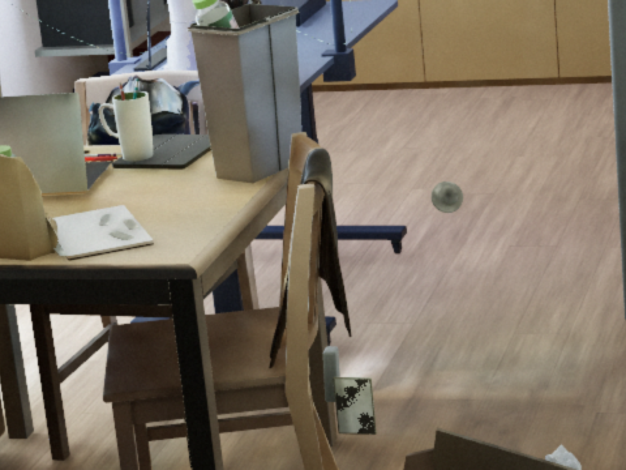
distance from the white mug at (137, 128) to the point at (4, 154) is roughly 0.5 m
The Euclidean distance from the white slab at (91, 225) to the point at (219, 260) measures 0.3 m.
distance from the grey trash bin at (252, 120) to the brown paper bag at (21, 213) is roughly 0.6 m
